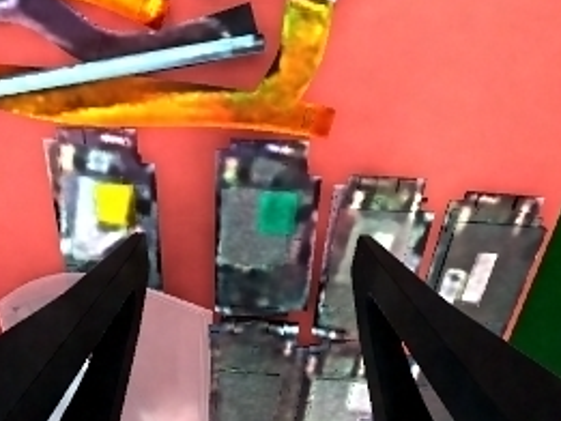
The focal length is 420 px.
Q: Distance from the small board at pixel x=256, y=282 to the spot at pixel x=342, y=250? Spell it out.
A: Four centimetres
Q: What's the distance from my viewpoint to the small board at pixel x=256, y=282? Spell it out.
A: Twenty-one centimetres
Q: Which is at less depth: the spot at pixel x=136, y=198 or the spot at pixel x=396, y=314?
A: The spot at pixel x=396, y=314
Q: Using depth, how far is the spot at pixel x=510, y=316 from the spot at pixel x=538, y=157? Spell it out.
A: Eight centimetres
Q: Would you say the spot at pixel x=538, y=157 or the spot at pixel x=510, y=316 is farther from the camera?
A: The spot at pixel x=510, y=316
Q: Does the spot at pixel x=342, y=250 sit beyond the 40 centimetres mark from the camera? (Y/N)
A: N
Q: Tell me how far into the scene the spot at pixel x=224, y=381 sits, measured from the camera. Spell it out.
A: Twenty-four centimetres
